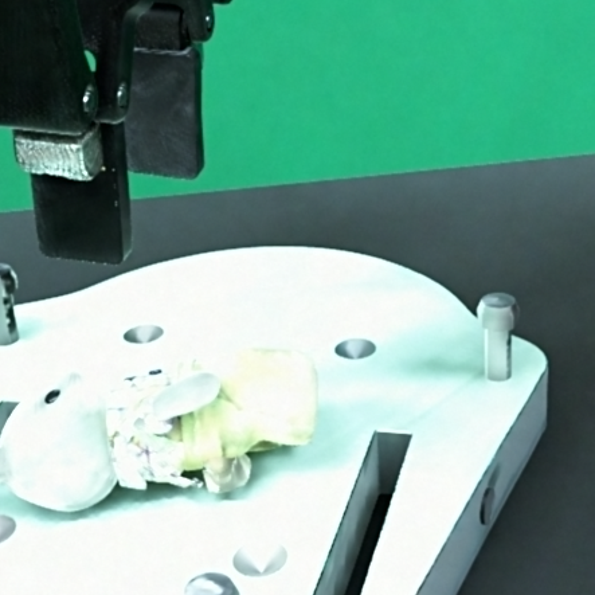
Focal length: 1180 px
Quick one: depth of the white bunny toy at column 92, row 429? Roughly is fine.

It's roughly 30 centimetres from the lens.

Quick one: depth of the spot at pixel column 512, row 447? Roughly is fine.

It's roughly 33 centimetres from the lens.

Quick one: depth of the spot at pixel column 402, row 262? Roughly is fine.

It's roughly 47 centimetres from the lens.

Quick one: depth of the spot at pixel column 314, row 347? Roughly is fine.

It's roughly 38 centimetres from the lens.

Quick one: depth of the spot at pixel column 520, row 485? Roughly is fine.

It's roughly 34 centimetres from the lens.

Quick one: depth of the spot at pixel column 516, row 308? Roughly is fine.

It's roughly 34 centimetres from the lens.

Measure the spot at pixel column 512, row 447 to the white bunny toy at column 92, row 429, straight line. Roughly is fine.

Close to 12 centimetres.

